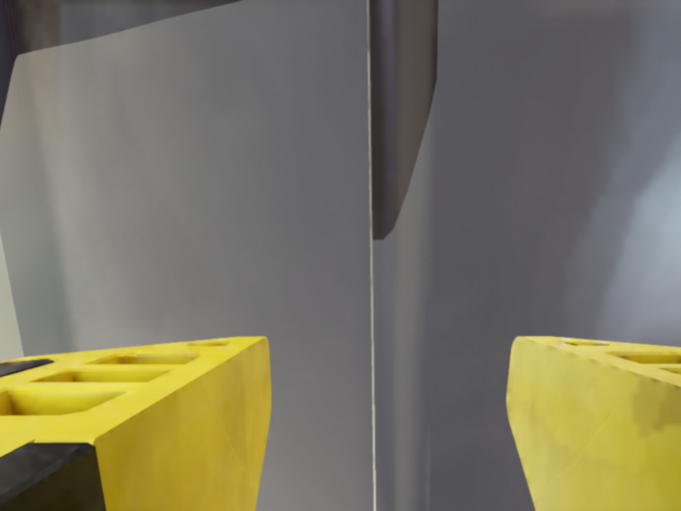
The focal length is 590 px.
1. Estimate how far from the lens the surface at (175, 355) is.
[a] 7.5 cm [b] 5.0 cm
[a]
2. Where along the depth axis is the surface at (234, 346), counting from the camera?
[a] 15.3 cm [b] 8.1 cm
[b]
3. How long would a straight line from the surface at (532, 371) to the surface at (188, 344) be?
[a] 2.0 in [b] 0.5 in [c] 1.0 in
[a]
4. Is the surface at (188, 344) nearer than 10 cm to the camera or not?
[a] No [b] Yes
[b]
